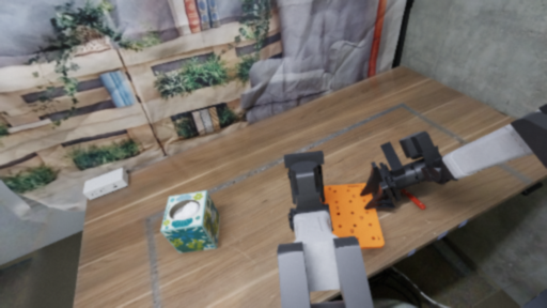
Which is nearest the camera out of the white box at (110,179) and the tissue box at (182,221)? The tissue box
Is it pixel (290,162) or pixel (319,62) that's farther from the camera? Pixel (319,62)
Tell me by how much pixel (451,65) is farther from the camera than pixel (337,272). About 76.9 cm
Camera distance of pixel (147,83)? About 87.3 cm
What distance is pixel (326,174) from the camera at? About 89.1 cm
Distance between the tissue box at (182,221) and the white box at (110,179) please About 47.0 cm
